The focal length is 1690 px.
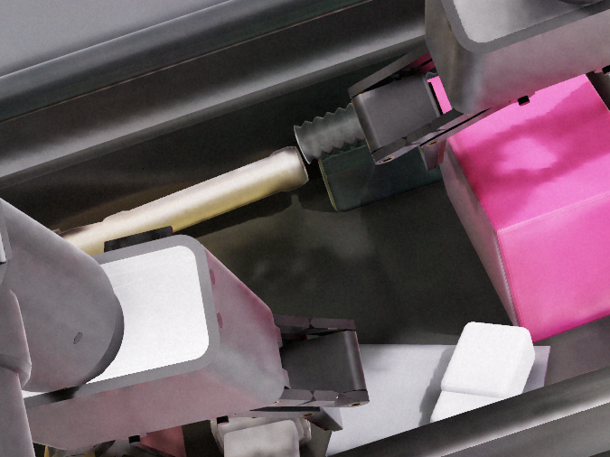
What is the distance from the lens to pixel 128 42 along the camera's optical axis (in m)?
0.87

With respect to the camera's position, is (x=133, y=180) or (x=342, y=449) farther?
(x=133, y=180)

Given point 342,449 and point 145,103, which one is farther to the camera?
point 145,103

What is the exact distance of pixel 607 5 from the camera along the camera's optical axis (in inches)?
21.77

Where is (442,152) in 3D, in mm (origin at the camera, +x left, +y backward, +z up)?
(-60, -741, 33)

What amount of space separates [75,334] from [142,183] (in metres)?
0.42

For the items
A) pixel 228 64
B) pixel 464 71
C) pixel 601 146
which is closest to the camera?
pixel 464 71

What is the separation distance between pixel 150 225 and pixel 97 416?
0.31 metres

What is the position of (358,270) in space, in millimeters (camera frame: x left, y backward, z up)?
(-27, -845, -21)

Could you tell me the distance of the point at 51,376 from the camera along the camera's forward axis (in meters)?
0.49

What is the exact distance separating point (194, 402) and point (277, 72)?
0.38 metres

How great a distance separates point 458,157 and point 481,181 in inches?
0.88

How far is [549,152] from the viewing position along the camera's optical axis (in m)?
0.76

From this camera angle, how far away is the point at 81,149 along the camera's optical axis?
931mm

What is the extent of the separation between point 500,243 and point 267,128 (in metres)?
0.19

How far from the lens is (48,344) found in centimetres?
47.2

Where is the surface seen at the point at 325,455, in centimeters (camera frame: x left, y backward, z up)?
(-0.9, -76.1, -10.2)

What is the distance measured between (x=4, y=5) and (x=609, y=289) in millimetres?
339

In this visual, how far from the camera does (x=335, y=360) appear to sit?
2.157 feet

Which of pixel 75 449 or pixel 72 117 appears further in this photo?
pixel 72 117

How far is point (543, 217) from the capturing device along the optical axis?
73.3 cm

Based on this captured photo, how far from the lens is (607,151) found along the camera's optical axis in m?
0.75

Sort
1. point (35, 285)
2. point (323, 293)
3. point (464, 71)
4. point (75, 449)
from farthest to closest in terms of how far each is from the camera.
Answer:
point (323, 293) > point (75, 449) > point (464, 71) > point (35, 285)
